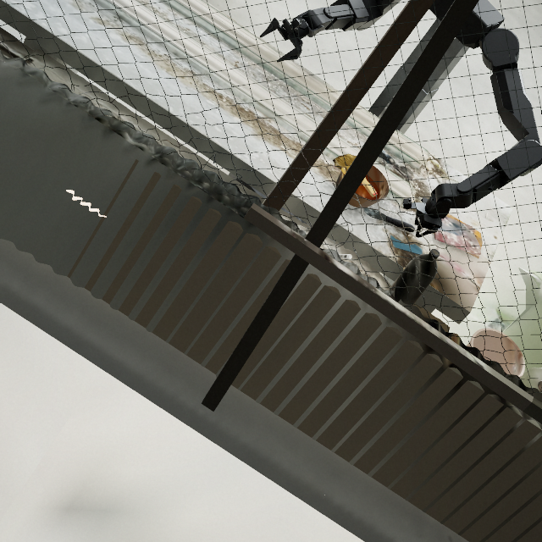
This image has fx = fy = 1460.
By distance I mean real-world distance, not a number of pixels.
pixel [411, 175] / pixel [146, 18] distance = 1.04 m
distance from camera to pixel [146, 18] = 4.80 m
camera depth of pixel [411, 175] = 4.95 m
